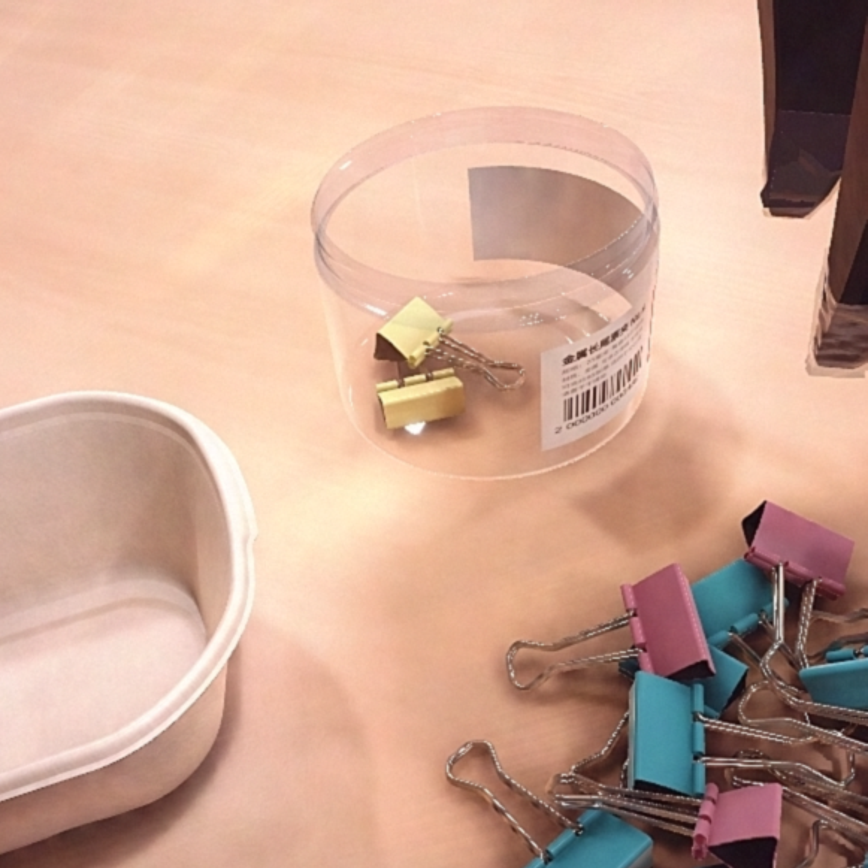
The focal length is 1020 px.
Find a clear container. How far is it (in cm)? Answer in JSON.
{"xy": [541, 262], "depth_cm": 35.4}
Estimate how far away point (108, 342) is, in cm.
37.1
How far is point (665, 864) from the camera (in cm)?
21.6
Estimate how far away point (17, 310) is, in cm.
39.3
